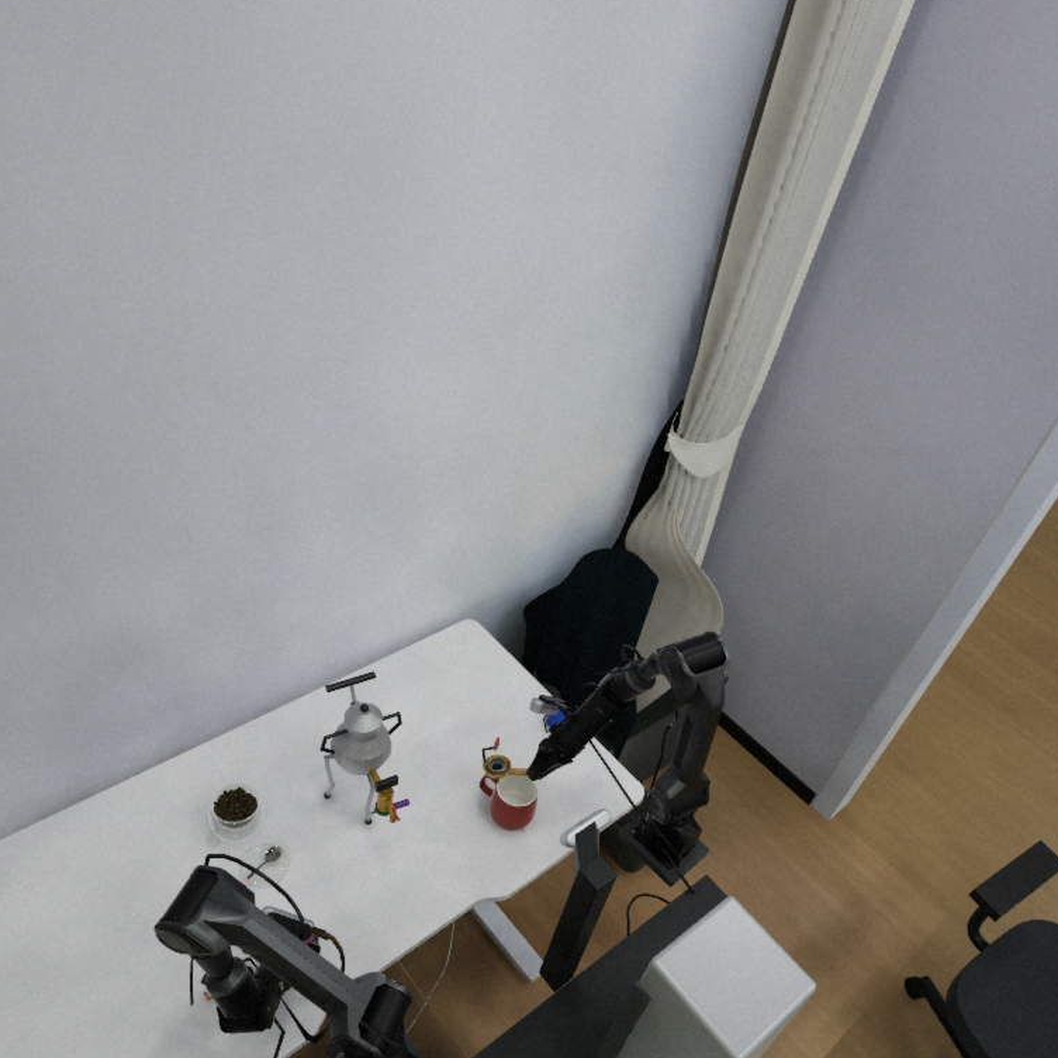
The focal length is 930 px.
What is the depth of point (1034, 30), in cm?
179.9
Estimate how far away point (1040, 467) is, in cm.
207.1
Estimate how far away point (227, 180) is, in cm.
121.7
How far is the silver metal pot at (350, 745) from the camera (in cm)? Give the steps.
Physical span ≈ 12.6 cm
Opposite edges: (322, 743), (391, 749)
Span in the image = sqrt((391 - 322)^2 + (749 - 743)^2) = 69 px
Distance from the camera = focal length * physical span / span in the image = 930 * 12.6 / 69 = 169.8 cm
